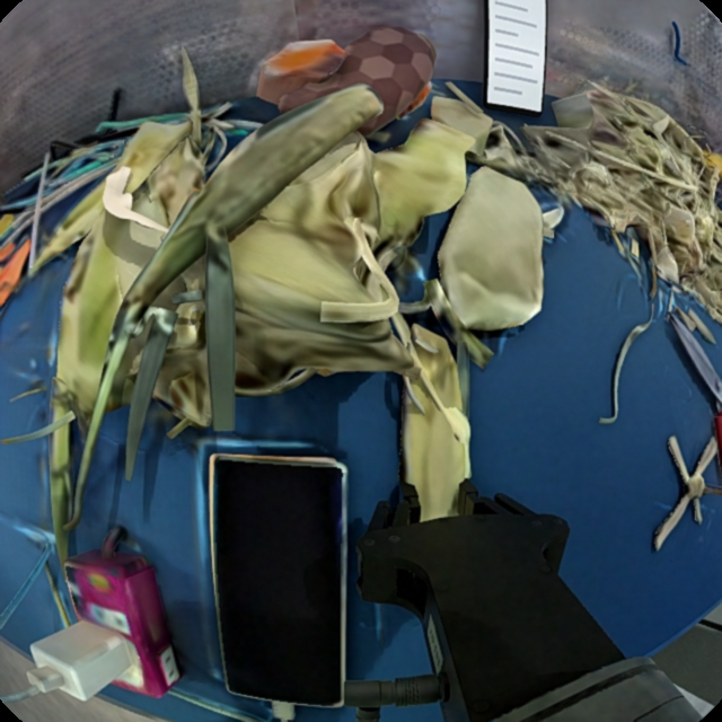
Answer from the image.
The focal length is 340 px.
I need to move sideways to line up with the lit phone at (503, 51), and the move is 0.105 meters right.
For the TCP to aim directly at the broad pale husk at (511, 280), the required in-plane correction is 0.057 meters right and 0.127 meters up.
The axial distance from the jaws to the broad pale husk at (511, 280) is 0.030 meters.
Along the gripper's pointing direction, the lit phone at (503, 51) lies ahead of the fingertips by 0.065 meters.
